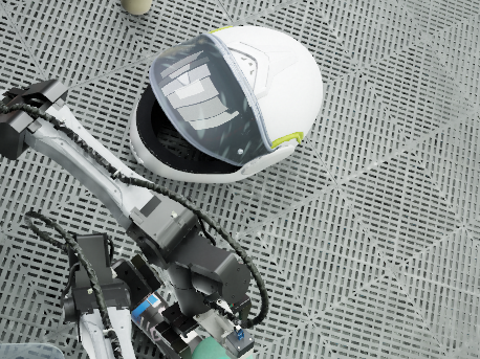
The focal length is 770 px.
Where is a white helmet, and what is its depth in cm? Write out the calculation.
Pixel: (259, 107)
Endpoints: (136, 104), (320, 104)
Size in pixels = 320 - 136 = 184 px
Real size ≈ 33.0 cm
Distance = focal length × real size / size in pixels = 770 × 33.0 / 184 = 138.1 cm
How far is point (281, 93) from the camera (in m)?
1.306
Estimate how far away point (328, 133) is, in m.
1.569
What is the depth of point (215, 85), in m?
1.263
